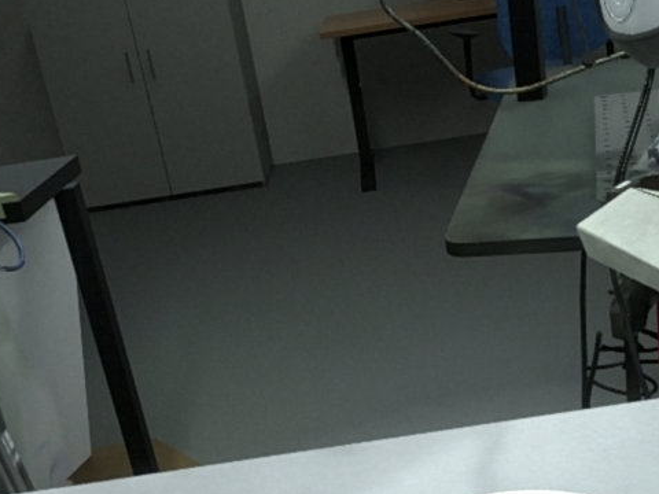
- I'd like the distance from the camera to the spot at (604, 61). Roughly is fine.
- Estimated at 81 cm.
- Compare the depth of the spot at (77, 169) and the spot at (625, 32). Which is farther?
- I'd go with the spot at (77, 169).
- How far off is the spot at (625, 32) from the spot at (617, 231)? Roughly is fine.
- ~11 cm
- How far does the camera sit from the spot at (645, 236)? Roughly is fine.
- 38 cm or so.
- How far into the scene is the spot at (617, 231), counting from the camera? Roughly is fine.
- Somewhere near 39 cm.
